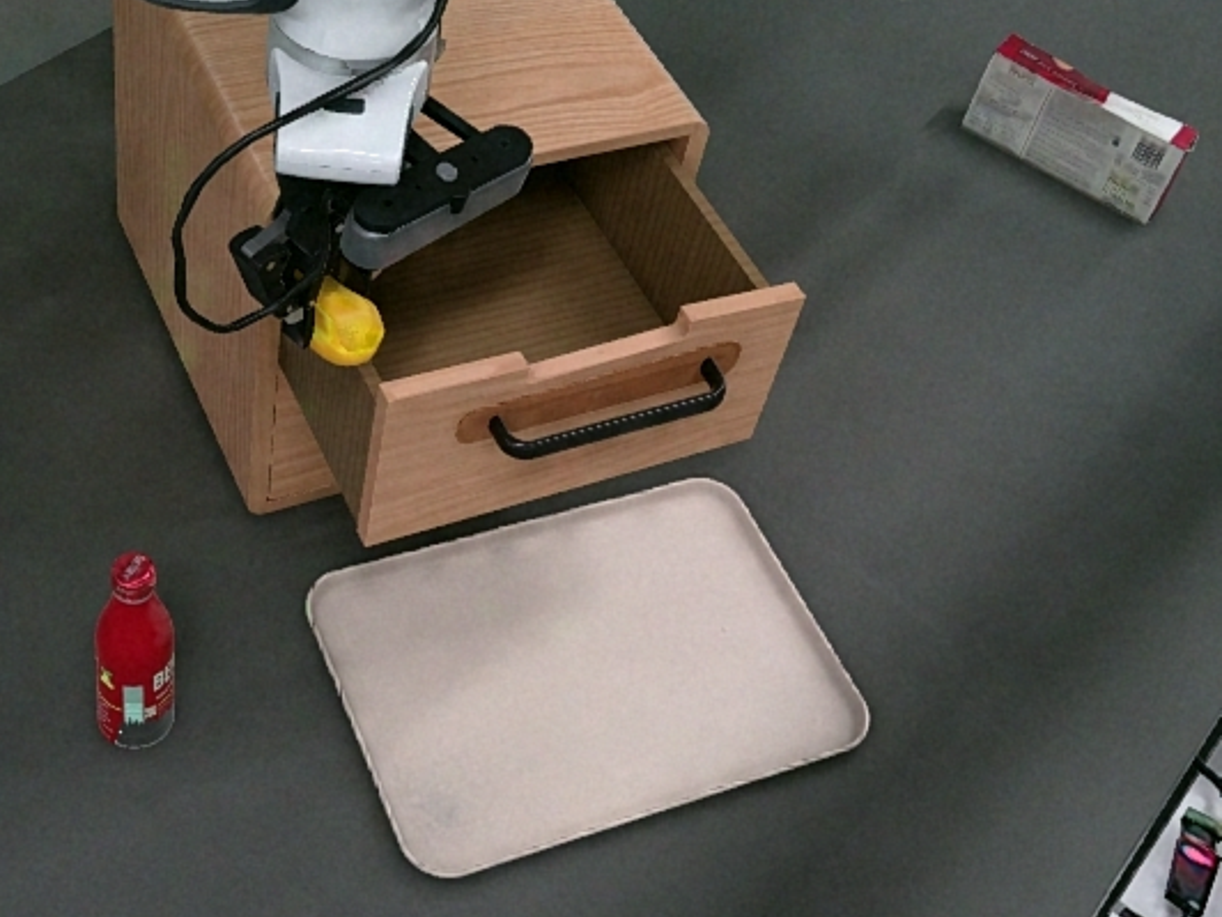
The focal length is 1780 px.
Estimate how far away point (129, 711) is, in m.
1.217
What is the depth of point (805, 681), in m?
1.369
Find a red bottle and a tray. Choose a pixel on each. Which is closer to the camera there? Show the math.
Red bottle: pixel (129, 630), depth ≈ 116.0 cm
Tray: pixel (451, 711), depth ≈ 131.0 cm
Compare the depths: 116.0 < 131.0
Closer to the camera: red bottle
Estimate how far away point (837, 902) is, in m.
1.252
